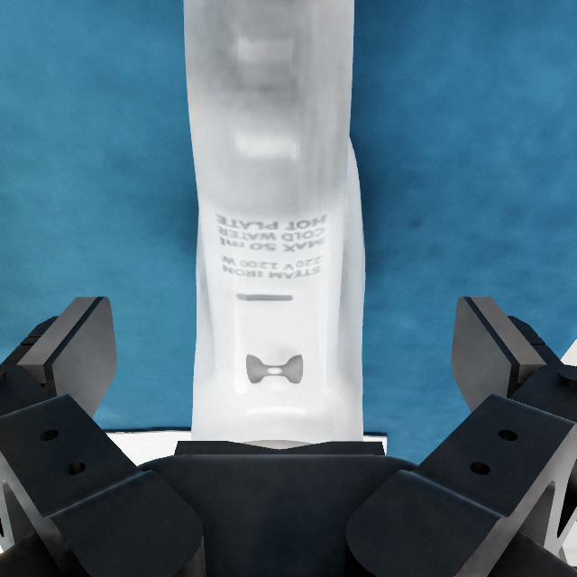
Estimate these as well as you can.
Give me the depth of the spot at pixel (x=67, y=304). A rough figure will do.
=> 10 inches
In this image, is the spot at pixel (x=219, y=244) over 9 inches away from the camera?
=> no
I want to know how far the spot at pixel (x=419, y=75) is from the spot at pixel (x=352, y=431). A rough figure will do.
=> 4 inches
How far does the spot at pixel (x=13, y=160) lie from the point of view of this shot? A rough figure will do.
=> 8 inches
